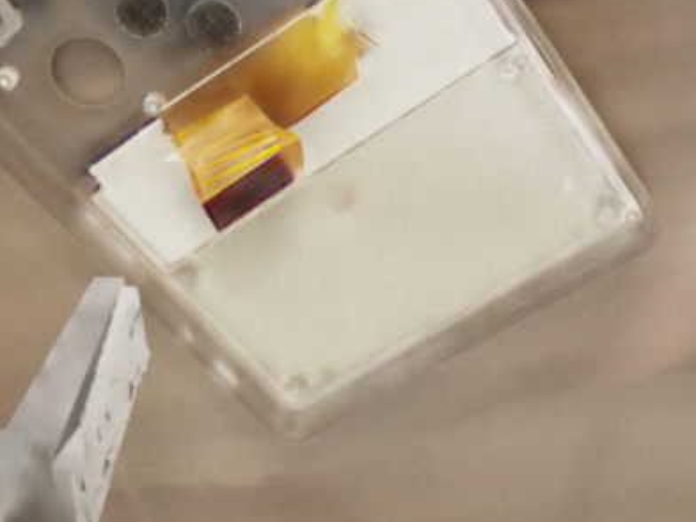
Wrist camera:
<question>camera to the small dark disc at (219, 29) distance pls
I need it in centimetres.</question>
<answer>Maybe 16.4 centimetres.</answer>
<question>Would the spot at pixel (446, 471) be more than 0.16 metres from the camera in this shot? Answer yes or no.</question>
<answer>Yes.</answer>
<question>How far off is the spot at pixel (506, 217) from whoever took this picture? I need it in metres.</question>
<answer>Somewhere near 0.183 metres.</answer>
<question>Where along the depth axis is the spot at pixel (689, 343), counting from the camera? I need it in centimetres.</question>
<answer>20.3 centimetres, roughly.</answer>
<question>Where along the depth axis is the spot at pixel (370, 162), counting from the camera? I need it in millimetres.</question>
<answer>About 178 millimetres from the camera.</answer>
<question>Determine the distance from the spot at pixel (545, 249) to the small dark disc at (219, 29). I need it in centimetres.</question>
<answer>Approximately 7.1 centimetres.</answer>
